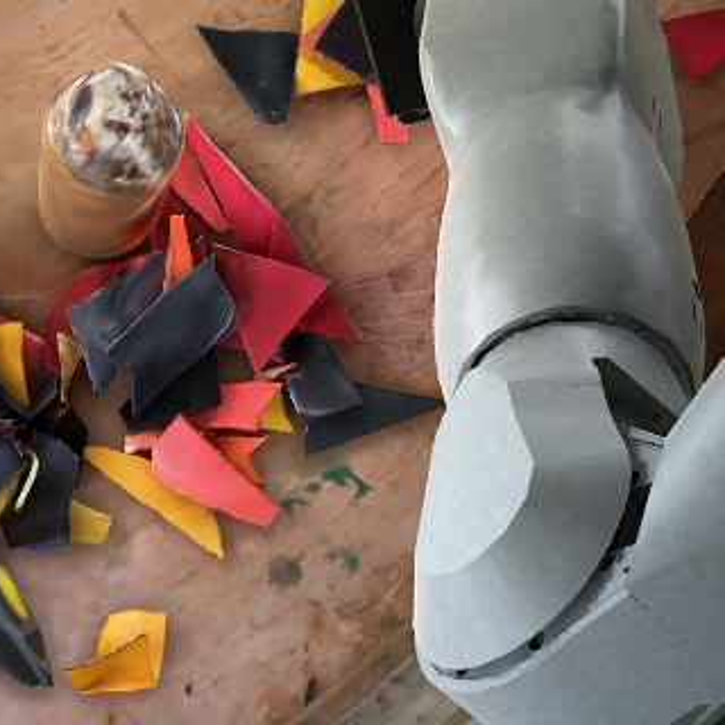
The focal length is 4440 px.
**How broad is the tan cylinder?**
0.07 m

**I'd like to know the distance between the long red scrap at (x=243, y=200) and the salmon scrap at (x=239, y=406).**
0.12 m

**I need the actual distance from the tan cylinder at (x=123, y=164) to the black scrap at (x=173, y=404), not the on-screen one.**
0.12 m

